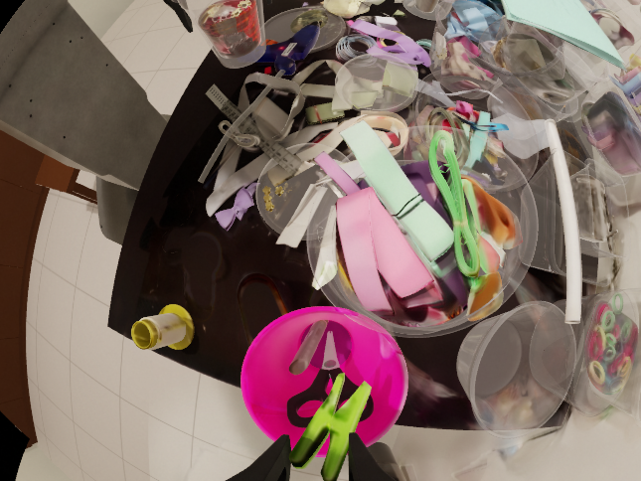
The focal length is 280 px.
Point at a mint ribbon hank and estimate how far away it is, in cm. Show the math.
Pixel: (361, 138)
Edge pixels: (381, 200), (408, 179)
Size in the image = √((408 − 381)² + (200 − 179)²) = 34 px
Real size ≈ 2.4 cm
Distance = focal length × real size ÷ size in the image = 280 × 2.4 ÷ 34 = 19.8 cm
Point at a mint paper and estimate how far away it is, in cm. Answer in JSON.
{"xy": [525, 10], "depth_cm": 15.1}
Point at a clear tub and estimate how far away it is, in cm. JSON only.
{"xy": [518, 388], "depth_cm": 26.5}
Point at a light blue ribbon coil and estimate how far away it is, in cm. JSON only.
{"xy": [363, 38], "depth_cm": 33.8}
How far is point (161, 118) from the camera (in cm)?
45.7
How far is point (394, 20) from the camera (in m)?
0.33
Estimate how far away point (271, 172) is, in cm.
30.6
